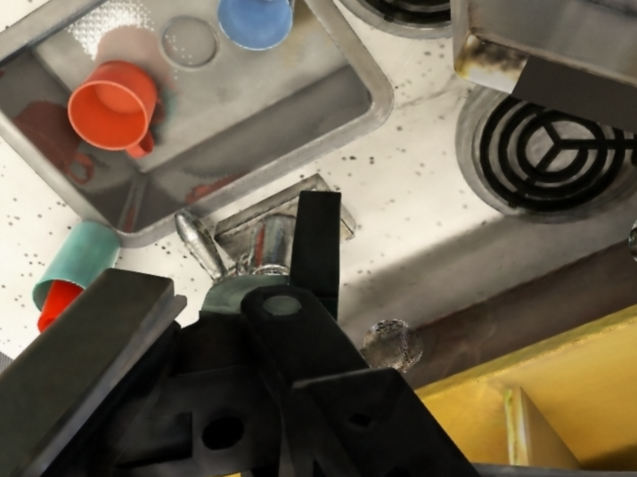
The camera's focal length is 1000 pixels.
the blue cup near (246, 0) depth estimate (centimeters): 67
the tap lever near (195, 230) depth from viewpoint (centimeters): 70
viewer distance to the red cup near (110, 118) (centimeters): 75
closer to viewer point (181, 129) vs point (130, 354): point (130, 354)
lens-to-point (320, 450) distance (centimeters): 10
